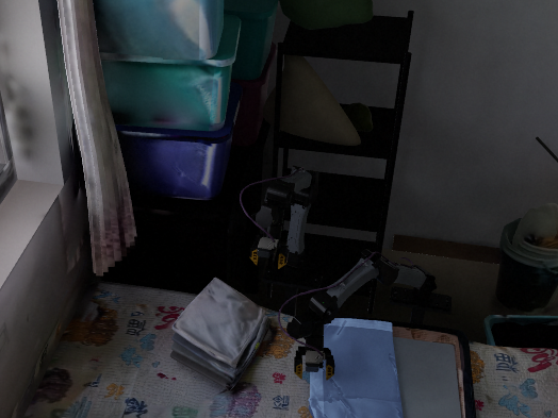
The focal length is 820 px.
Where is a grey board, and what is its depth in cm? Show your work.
Pixel: (421, 358)
Edge pixels: (398, 380), (456, 374)
Size in pixels = √((456 - 398)² + (380 - 374)²) = 58 px
Actual size ≈ 19.4 cm
Distance from the camera = focal length · actual size / size in pixels = 820 · 19.4 / 58 = 274.3 cm
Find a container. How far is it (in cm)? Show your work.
Pixel: (538, 238)
Edge pixels: (542, 205), (542, 258)
Size in pixels = 258 - 205 = 53 px
Actual size ≈ 22.0 cm
Distance from the camera = focal length · actual size / size in pixels = 820 · 22.0 / 53 = 340.4 cm
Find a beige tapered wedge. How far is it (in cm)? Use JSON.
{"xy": [319, 114], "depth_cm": 302.7}
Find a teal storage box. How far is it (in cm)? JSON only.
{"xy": [191, 84], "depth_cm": 263.9}
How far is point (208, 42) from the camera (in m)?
2.53
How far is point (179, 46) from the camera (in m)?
2.54
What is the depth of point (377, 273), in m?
2.61
